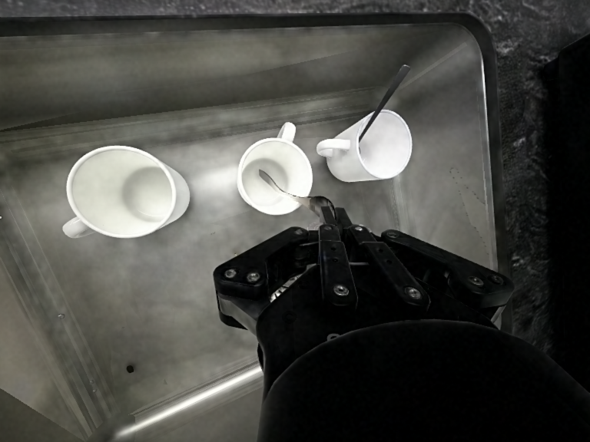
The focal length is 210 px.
For this image, determine the depth of the utensil seen at (400, 73). [inches]
Answer:
Looks like 7.2 in.
For this image, determine the depth of the white mug seen at (97, 181). [inches]
Answer:
Looks like 7.7 in.
For this image, determine the depth of the spot at pixel (119, 254). [inches]
Answer:
Looks like 10.1 in.
For this image, determine the depth of the spot at pixel (429, 155). [inches]
Answer:
Looks like 11.9 in.
For this image, determine the depth of the spot at pixel (61, 417). [inches]
Answer:
Looks like 8.9 in.
